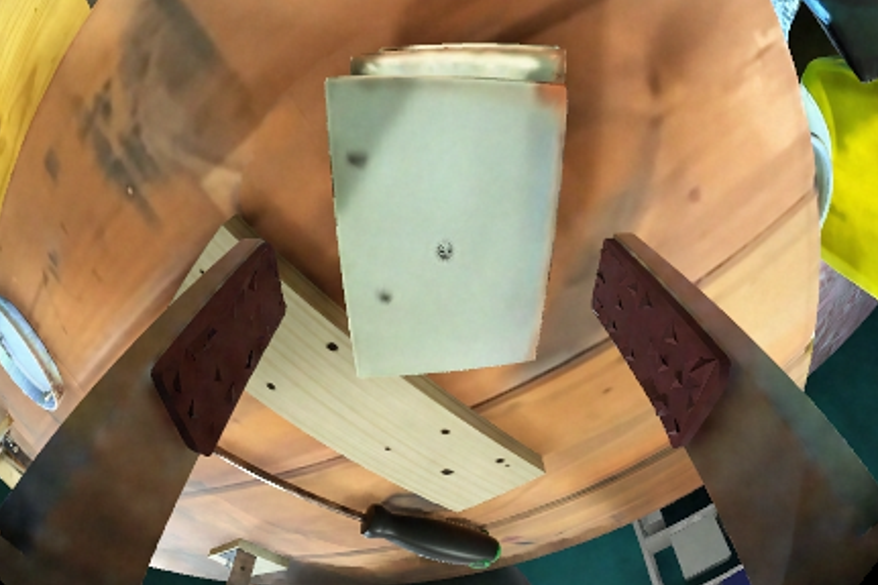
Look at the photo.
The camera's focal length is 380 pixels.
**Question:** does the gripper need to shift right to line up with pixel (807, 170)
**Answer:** Yes

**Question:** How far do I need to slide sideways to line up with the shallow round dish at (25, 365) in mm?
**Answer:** 322 mm to the left

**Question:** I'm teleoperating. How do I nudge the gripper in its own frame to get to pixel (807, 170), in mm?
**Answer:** 163 mm to the right; 22 mm up; 44 mm forward

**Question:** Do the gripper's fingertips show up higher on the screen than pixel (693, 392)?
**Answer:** Yes

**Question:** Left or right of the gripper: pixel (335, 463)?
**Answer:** Left

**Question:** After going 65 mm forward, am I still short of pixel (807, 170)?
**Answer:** No

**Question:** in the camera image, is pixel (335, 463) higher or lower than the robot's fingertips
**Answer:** Lower

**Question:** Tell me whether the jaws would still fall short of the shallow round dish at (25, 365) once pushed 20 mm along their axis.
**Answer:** Yes

